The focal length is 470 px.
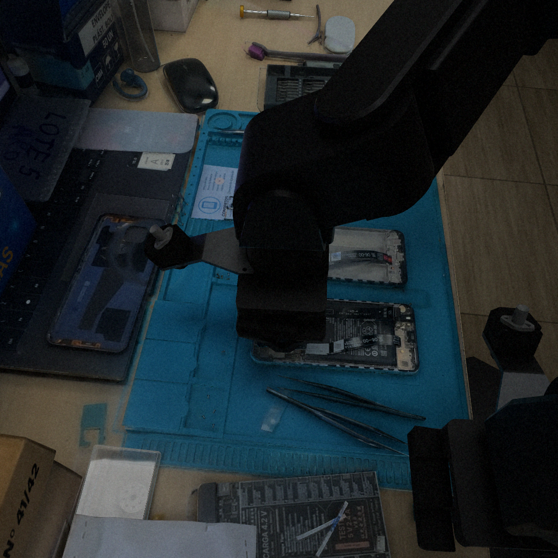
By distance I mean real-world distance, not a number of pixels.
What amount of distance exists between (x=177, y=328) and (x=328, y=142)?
0.888ft

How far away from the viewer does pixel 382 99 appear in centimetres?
22.6

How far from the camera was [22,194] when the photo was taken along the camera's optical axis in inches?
20.62

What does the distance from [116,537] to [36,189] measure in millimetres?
375

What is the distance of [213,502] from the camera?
0.368 m

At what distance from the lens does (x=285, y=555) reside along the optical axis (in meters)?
0.357

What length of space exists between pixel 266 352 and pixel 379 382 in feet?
0.360

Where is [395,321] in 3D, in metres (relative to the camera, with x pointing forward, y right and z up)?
(0.469, 0.117, -0.043)

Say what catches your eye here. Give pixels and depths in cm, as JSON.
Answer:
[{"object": "blue phone back cover", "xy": [115, 304], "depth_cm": 46.0}, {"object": "black mouse", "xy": [197, 87], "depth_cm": 63.6}]

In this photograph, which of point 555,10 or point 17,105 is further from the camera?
point 17,105

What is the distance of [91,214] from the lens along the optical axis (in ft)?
1.720

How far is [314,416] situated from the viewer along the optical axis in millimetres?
421

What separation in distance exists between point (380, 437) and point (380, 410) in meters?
0.024

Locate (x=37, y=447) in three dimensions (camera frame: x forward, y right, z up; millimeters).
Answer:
(286, -147, -103)

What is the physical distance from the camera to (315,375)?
1.451 ft

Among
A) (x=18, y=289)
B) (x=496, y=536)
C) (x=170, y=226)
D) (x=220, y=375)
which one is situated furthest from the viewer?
(x=18, y=289)

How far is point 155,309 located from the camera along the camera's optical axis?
0.462m

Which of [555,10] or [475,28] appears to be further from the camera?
[555,10]
